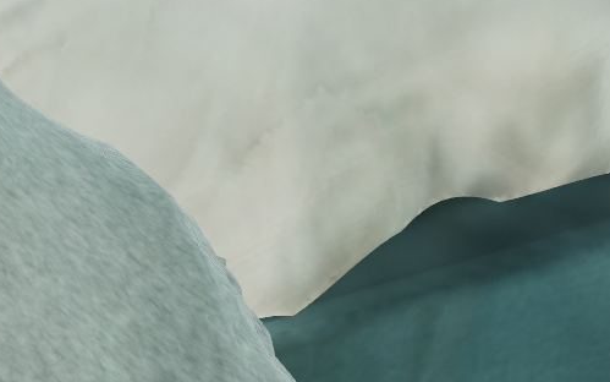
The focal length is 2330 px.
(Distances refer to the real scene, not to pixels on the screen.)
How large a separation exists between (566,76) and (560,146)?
0.117 ft

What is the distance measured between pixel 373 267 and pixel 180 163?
112 millimetres

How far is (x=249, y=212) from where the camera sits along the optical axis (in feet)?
2.917

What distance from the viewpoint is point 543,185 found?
98.8cm

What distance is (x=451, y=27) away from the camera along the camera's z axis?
2.990ft

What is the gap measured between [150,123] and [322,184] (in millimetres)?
84

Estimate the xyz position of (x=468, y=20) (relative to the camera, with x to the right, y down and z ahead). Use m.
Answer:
(0.064, -0.067, 0.914)

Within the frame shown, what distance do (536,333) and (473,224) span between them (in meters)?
0.055

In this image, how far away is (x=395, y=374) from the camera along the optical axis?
3.125 ft

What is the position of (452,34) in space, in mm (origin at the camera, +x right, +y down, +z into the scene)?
(58, -61, 914)

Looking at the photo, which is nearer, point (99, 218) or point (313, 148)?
point (99, 218)

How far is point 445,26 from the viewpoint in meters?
0.909

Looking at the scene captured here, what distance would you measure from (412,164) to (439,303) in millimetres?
57

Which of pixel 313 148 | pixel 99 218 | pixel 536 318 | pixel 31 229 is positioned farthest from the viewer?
pixel 536 318

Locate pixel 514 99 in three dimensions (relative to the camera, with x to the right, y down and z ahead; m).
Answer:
(0.085, -0.037, 0.950)

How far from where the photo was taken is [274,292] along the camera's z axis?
90.8 centimetres

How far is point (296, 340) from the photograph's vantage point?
915 millimetres

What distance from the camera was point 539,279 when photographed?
96.2 centimetres

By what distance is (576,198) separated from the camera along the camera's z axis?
98.6 cm

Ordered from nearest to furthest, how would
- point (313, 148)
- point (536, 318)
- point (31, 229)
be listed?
point (31, 229), point (313, 148), point (536, 318)

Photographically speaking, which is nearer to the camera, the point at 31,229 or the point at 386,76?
the point at 31,229

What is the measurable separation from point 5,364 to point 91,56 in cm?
45.3

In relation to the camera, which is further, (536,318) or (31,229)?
(536,318)
